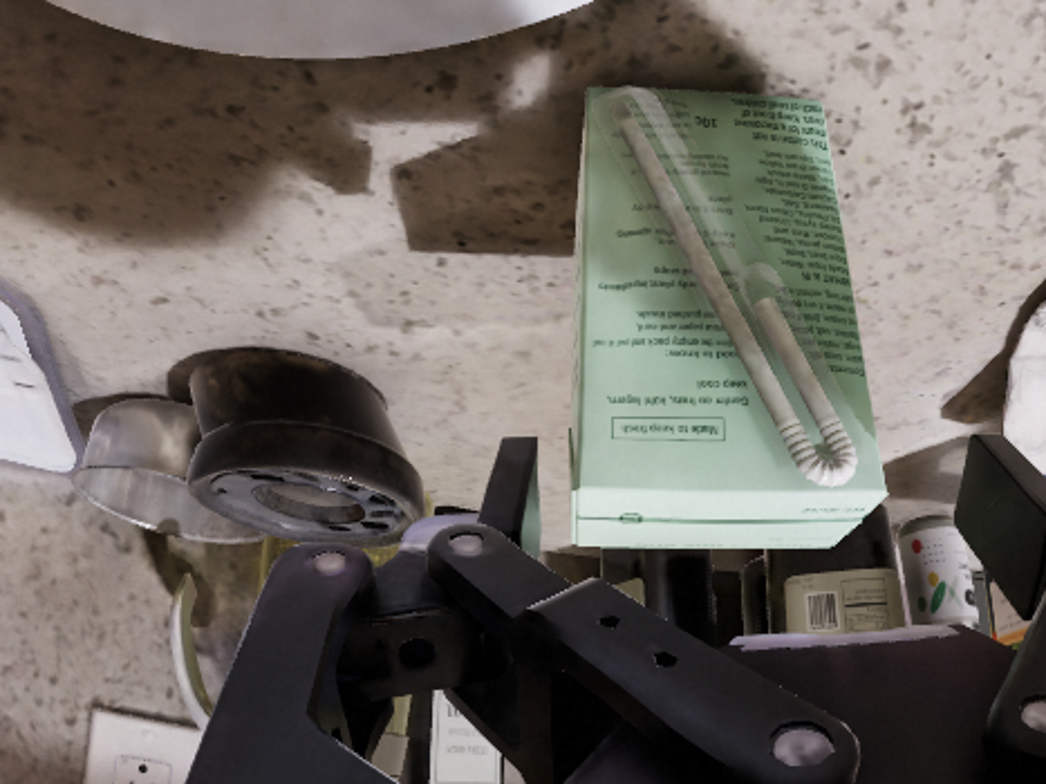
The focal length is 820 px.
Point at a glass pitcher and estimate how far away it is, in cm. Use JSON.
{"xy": [195, 704], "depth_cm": 34.8}
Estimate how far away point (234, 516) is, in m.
0.332
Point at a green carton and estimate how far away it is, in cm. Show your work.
Position in the image: (729, 328)
Edge pixels: (573, 316), (857, 316)
Apparent span = 857 - 573 = 284 px
Real span ≈ 6.2 cm
Depth = focal length * real span / apparent span = 820 * 6.2 / 284 = 17.9 cm
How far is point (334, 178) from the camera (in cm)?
23.3
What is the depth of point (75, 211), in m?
0.239
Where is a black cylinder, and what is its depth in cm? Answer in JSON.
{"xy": [283, 437], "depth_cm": 28.1}
